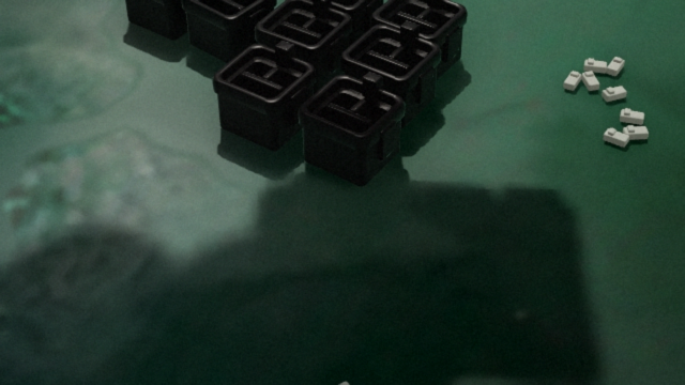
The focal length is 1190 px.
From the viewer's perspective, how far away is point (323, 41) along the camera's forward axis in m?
0.451

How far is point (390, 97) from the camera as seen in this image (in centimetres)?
42.6

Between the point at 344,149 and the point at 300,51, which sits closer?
the point at 344,149

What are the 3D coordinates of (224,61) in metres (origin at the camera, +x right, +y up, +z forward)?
(-0.048, 0.053, 0.481)

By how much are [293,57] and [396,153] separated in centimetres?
5.3

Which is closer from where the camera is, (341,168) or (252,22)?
(341,168)

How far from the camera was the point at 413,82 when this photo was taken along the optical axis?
437 millimetres

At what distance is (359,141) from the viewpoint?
0.409 m

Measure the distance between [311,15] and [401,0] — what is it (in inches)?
1.45

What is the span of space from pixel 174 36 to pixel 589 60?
16.8cm

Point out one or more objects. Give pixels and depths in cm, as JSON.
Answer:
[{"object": "small white block", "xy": [635, 117], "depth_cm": 44.9}, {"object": "black box", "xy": [259, 109], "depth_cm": 42.8}]

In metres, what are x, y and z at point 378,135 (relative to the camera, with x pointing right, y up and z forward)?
(0.012, 0.020, 0.414)

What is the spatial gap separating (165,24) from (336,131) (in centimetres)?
11.5

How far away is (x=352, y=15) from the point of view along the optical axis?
0.469 metres

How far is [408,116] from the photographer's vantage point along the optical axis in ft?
1.469

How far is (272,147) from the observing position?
1.437ft

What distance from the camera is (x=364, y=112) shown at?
429 mm
